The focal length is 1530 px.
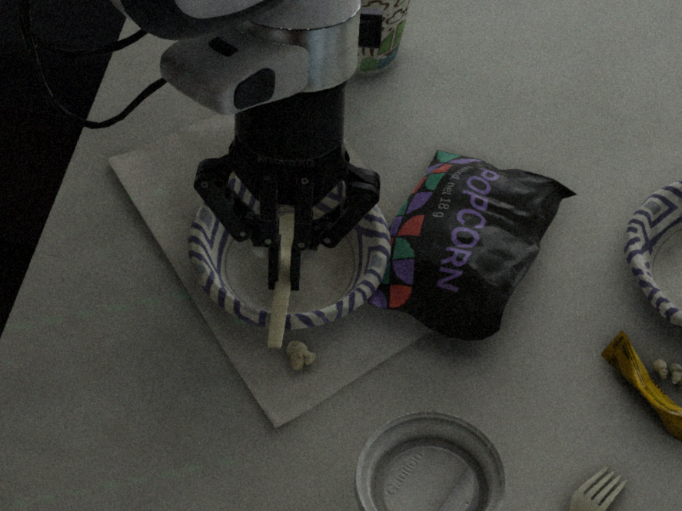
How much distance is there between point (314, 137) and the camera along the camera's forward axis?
3.344 ft

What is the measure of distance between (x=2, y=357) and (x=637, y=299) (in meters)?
0.481

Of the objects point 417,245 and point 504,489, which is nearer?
point 504,489

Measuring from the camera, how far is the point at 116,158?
123.3cm

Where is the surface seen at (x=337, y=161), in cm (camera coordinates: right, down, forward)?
(-0.3, -6.4, 105.3)

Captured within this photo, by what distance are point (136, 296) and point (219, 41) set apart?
0.867 feet

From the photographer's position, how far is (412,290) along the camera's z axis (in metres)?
1.128

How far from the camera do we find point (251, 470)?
3.556 feet

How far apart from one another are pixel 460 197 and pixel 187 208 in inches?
8.49

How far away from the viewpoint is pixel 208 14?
2.960 feet

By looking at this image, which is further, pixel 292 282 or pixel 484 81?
pixel 484 81

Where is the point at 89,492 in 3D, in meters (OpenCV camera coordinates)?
(-0.175, 0.165, 1.071)

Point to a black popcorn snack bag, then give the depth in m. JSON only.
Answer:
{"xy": [499, 219], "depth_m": 1.160}

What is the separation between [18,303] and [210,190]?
0.193m

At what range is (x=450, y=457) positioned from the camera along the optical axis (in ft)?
3.205

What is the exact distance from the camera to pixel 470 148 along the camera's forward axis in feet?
4.120

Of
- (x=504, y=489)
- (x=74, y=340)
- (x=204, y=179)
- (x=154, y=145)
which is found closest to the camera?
(x=504, y=489)

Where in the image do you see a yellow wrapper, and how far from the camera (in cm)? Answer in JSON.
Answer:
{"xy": [681, 420], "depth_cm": 110.0}

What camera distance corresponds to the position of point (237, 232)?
1090mm
